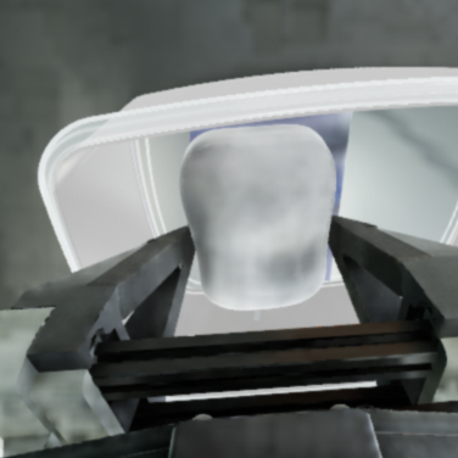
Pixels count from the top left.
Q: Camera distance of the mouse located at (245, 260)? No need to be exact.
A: 13 cm
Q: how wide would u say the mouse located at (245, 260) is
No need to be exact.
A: 6 cm
